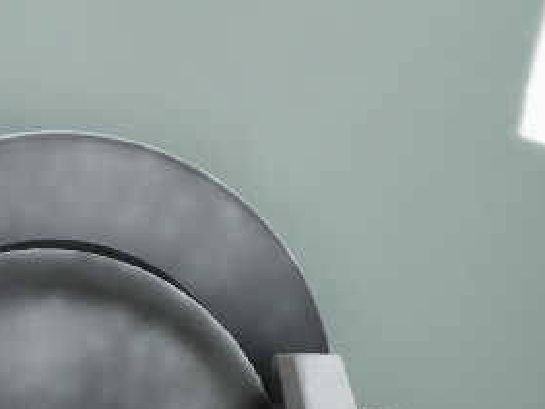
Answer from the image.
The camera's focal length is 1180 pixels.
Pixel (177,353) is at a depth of 10.3 cm.
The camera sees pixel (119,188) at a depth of 12.1 cm.
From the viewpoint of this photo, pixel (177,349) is 10.3 cm away.
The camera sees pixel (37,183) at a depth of 12.0 cm.
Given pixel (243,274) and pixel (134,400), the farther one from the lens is pixel (243,274).
